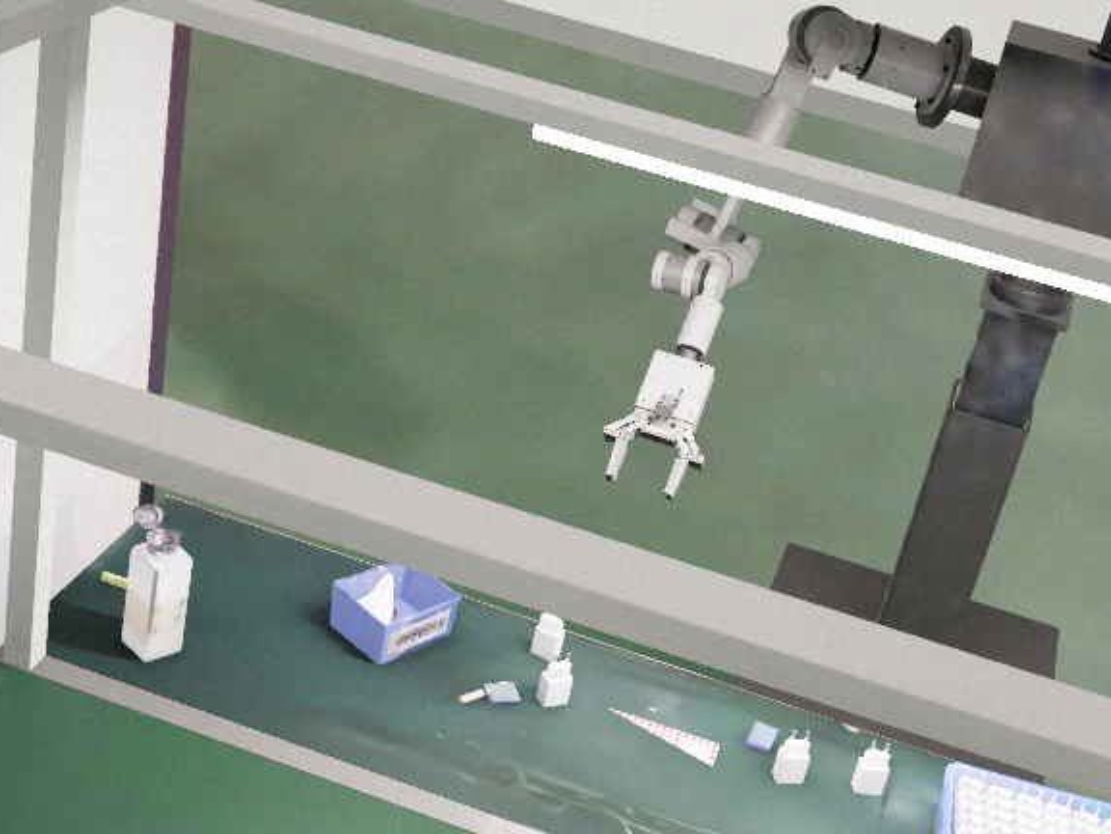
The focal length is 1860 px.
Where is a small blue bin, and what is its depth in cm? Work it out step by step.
Position in the image: (423, 599)
Opposite edges: (337, 629), (450, 589)
Span in pixels = sqrt((450 - 337)^2 + (629 - 589)^2) = 120 px
Real span: about 16.7 cm
Depth = focal length * real span / span in pixels = 1860 * 16.7 / 120 = 258.9 cm
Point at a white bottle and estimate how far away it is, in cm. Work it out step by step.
Position in the image: (157, 626)
Opposite edges: (125, 600), (186, 607)
Span in pixels = sqrt((186 - 125)^2 + (607 - 600)^2) = 61 px
Real span: about 8.0 cm
Depth = focal length * real span / span in pixels = 1860 * 8.0 / 61 = 243.9 cm
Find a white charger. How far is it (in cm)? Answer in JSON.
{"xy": [785, 763], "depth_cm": 245.9}
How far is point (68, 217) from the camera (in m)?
2.11
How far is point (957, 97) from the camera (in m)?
2.91
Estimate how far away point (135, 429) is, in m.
1.28
